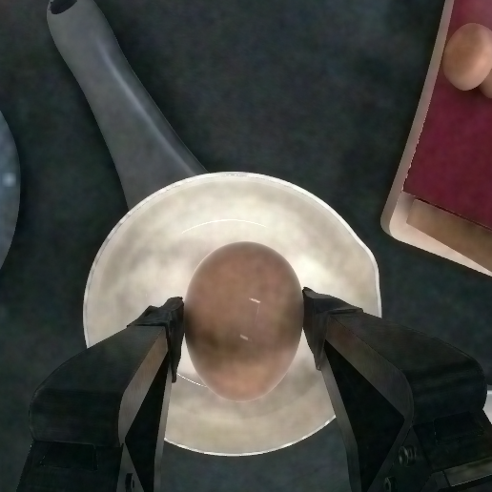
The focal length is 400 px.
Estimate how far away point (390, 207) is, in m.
0.166
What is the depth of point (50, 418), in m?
0.072
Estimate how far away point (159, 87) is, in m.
0.152
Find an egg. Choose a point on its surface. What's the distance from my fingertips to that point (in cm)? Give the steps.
Where the fingertips would meet: pixel (240, 298), depth ≈ 14.8 cm
Egg: pixel (263, 332), depth ≈ 12.0 cm
Forward = object depth - fingertip depth = 12.0 - 14.8 = -2.8 cm
Right of the fingertips ≈ 0.5 cm
Down from the fingertips ≈ 0.8 cm
Straight-line distance = sqrt(forward^2 + right^2 + down^2) = sqrt((-2.8)^2 + 0.5^2 + 0.8^2) = 3.0 cm
